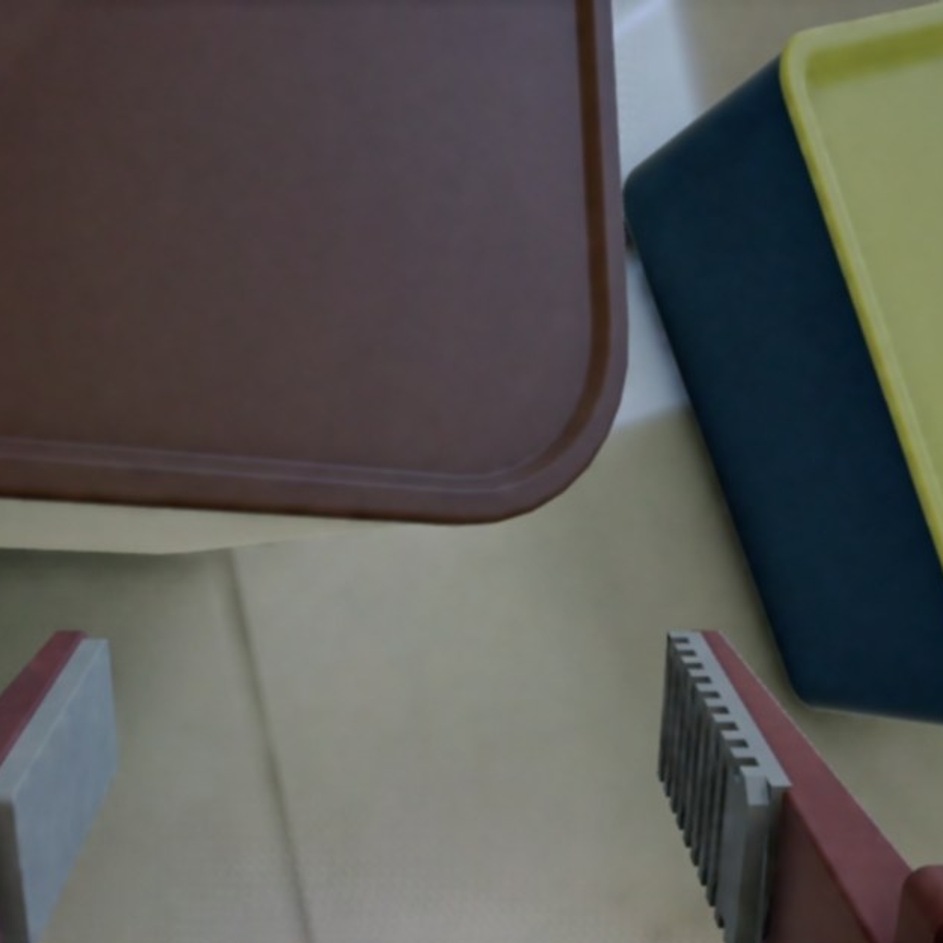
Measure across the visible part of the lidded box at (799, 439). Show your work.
Physical size ≈ 21.3 cm
Edge pixels: (698, 117), (887, 718)
Size in pixels = √((887 - 698)² + (718 - 117)²) = 630 px
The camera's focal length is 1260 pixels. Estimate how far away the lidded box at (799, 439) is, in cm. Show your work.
Distance from the camera = focal length · physical size / size in pixels = 1260 · 21.3 / 630 = 42.6 cm
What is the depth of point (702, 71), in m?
0.490
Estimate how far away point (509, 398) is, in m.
0.241
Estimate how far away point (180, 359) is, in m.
0.206
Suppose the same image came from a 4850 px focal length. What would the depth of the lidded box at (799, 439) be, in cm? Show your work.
Distance from the camera = focal length · physical size / size in pixels = 4850 · 21.3 / 630 = 164.0 cm
